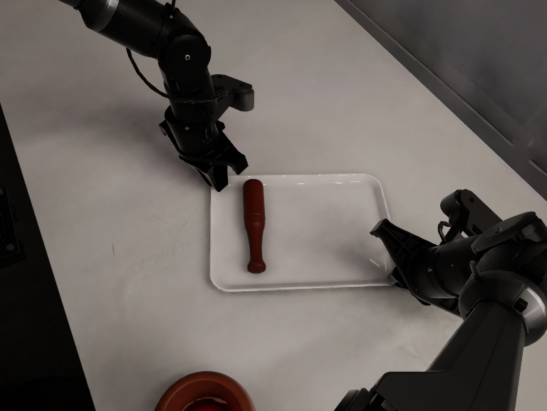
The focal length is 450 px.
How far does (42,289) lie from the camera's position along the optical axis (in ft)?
4.53

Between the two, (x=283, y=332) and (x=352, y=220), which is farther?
(x=352, y=220)

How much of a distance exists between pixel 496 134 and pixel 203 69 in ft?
2.16

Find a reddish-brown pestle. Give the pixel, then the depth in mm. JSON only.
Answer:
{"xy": [253, 234], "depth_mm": 608}

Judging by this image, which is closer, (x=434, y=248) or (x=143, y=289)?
(x=434, y=248)

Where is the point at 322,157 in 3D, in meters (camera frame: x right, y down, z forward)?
(0.080, -0.079, 0.737)

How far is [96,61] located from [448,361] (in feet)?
2.71

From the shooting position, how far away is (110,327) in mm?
559

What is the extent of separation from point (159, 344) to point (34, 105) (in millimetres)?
495

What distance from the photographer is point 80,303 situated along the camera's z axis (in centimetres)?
57.6

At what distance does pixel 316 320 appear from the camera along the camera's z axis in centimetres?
57.6

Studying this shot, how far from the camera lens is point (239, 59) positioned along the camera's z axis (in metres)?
0.88

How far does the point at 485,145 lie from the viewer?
2.520ft

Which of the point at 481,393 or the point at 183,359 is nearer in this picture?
the point at 481,393

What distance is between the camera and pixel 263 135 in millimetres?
760

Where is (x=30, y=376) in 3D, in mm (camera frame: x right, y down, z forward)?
(-665, 466, 1233)

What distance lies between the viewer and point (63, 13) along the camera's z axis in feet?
3.07

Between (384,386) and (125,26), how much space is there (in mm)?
397
